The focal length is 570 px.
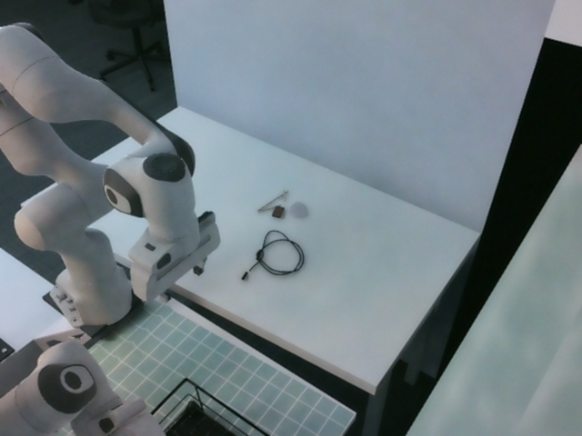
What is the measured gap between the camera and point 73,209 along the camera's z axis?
47.25 inches

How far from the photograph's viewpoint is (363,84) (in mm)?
1684

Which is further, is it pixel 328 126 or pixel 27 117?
pixel 328 126

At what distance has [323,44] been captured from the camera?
169.2 cm

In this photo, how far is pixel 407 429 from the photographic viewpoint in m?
2.066

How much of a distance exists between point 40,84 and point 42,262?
73.71 inches

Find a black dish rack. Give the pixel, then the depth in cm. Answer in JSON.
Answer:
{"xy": [195, 413], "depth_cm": 126.1}

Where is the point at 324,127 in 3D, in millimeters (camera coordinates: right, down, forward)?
(108, -295, 1866)

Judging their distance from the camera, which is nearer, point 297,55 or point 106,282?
point 106,282

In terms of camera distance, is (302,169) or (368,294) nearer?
(368,294)

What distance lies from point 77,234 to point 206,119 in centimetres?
104.7

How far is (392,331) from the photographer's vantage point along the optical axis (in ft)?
4.784

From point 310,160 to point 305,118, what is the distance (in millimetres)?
159

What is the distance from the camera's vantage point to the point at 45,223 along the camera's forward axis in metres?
1.164

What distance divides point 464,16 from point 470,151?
36.9 centimetres

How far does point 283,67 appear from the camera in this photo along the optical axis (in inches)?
72.10

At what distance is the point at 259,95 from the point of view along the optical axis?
1963 mm

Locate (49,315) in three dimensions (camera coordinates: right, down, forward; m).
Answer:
(-0.693, 0.281, 1.645)

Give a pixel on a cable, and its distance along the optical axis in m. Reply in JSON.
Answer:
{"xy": [261, 251], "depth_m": 1.658}
